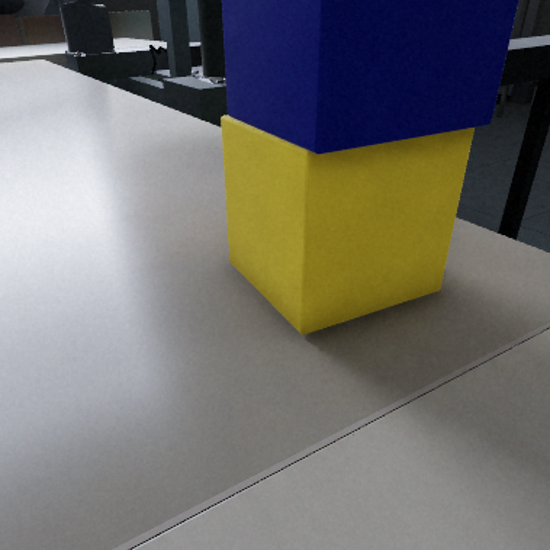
Which is farther from the spot the photo was taken from, the spot at pixel 288,523 or the yellow cube at 338,205? Reply in plain English.

The yellow cube at 338,205 is more distant.

How far away from the viewer does the spot at pixel 346,3 sit? Reply in plain English.

Depth: 4.3 inches.

How far is the spot at pixel 42,420 to the yellow cube at 338,205? Reply in plain English.

I'd say 4.0 inches.

At what distance from the camera does the spot at pixel 116,180 appear? Reply in plain English.

Maybe 11.9 inches.

Need the closer of the spot at pixel 420,267 and the spot at pixel 317,446 to the camera. Reply in plain English.

That's the spot at pixel 317,446.

the depth at the spot at pixel 79,424? Reply in plain English.

The camera is 4.8 inches from the spot at pixel 79,424.

